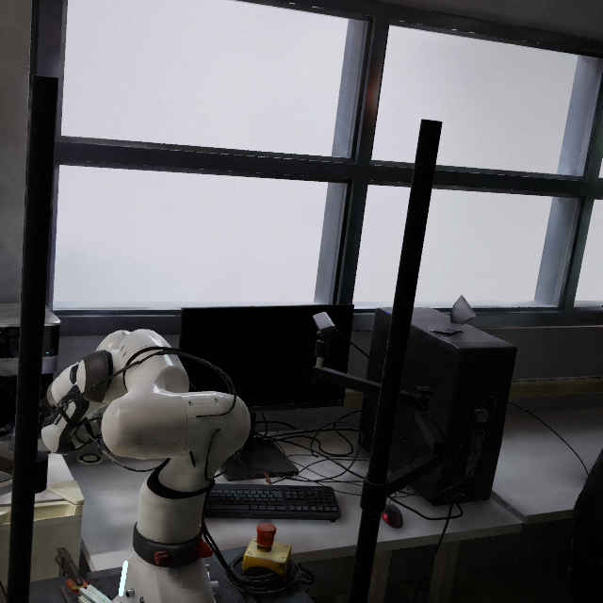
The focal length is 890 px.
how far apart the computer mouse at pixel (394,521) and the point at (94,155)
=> 1.33 m.
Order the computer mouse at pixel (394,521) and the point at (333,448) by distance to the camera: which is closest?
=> The computer mouse at pixel (394,521).
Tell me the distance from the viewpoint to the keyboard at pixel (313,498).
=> 2.50 m.
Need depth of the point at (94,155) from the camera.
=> 2.55 m.
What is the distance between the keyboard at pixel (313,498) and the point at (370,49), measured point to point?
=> 1.42 m.
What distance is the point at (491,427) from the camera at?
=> 2.62 m.
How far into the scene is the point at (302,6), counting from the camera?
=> 2.72 m.
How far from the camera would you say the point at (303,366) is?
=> 2.69 m.
